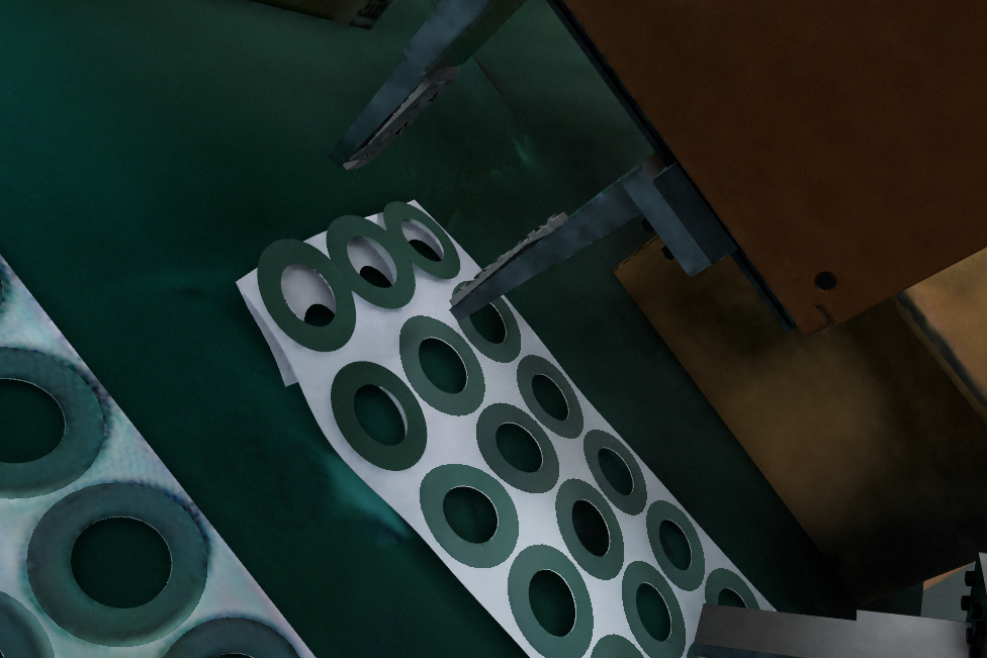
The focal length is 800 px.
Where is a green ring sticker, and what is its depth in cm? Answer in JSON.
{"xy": [367, 291], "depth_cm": 22.8}
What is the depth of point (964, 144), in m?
0.149
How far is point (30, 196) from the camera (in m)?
0.179
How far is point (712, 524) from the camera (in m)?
0.310
